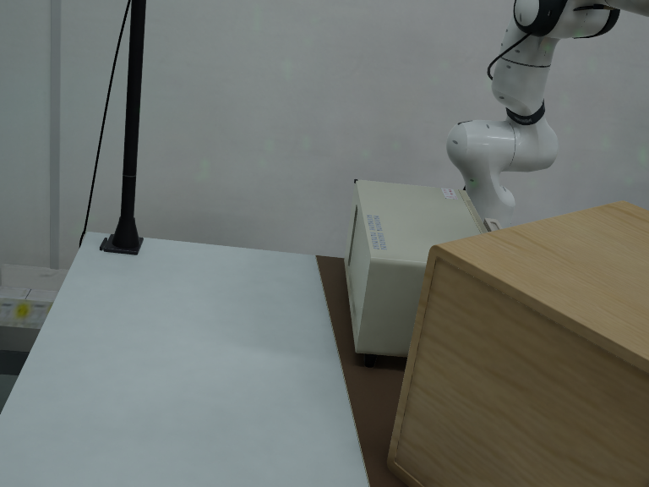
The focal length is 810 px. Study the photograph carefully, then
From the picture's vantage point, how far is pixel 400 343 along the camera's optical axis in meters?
1.280

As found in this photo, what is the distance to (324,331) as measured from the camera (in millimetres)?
1397

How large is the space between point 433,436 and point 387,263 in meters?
0.308

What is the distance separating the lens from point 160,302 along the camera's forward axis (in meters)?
1.413

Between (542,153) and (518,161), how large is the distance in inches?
2.18

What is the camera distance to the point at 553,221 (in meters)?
1.061

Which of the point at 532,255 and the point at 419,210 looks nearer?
the point at 532,255

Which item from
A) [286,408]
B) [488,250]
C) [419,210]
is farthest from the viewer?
[419,210]

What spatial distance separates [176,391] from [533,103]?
97.1cm

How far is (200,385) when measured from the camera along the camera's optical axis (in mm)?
1196

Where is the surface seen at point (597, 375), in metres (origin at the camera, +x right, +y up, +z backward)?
(0.270, -0.131, -0.801)

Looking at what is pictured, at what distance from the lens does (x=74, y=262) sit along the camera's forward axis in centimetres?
150.8

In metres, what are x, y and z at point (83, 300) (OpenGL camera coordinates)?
(-0.411, -0.097, -1.381)

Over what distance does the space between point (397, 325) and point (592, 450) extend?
0.480 metres

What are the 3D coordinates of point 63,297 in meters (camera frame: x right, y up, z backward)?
(-0.444, -0.091, -1.383)

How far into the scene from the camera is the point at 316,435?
1125 millimetres

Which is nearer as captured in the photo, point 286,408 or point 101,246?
point 286,408

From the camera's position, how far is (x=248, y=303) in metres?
1.454

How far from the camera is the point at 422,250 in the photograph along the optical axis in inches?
49.65

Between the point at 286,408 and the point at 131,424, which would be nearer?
the point at 131,424

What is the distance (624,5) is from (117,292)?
3.342ft

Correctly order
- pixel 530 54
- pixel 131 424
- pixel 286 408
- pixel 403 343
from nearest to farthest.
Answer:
pixel 131 424 → pixel 286 408 → pixel 403 343 → pixel 530 54

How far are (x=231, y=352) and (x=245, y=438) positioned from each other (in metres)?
0.220
